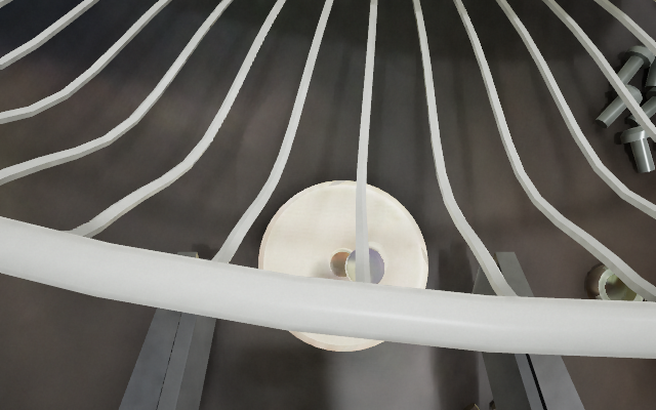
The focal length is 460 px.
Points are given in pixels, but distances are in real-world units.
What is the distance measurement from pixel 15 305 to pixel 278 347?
0.070m

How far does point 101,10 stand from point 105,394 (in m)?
0.108

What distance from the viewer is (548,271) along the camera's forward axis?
0.121 metres

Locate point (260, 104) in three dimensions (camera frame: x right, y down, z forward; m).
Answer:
(-0.019, -0.029, 0.131)

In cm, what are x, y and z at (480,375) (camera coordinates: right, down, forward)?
(3.9, 4.3, 11.6)

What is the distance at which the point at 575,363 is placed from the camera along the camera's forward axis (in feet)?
0.384

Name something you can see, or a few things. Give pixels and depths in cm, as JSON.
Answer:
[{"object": "white wire fan guard", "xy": [127, 265], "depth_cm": 3.1}, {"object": "short screw", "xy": [643, 161], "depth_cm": 12.4}]

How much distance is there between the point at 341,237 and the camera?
11.0cm

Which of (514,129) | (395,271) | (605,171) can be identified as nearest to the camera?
(605,171)

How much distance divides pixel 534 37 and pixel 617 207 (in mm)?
54

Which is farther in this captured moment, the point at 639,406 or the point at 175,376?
the point at 639,406

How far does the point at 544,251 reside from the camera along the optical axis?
122 mm

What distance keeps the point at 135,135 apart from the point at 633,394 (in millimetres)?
148

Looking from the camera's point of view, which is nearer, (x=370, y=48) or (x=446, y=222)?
(x=370, y=48)

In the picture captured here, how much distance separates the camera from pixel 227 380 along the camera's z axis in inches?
4.57

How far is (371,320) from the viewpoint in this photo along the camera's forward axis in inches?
1.18

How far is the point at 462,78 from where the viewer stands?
13.2cm

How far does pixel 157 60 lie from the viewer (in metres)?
0.133
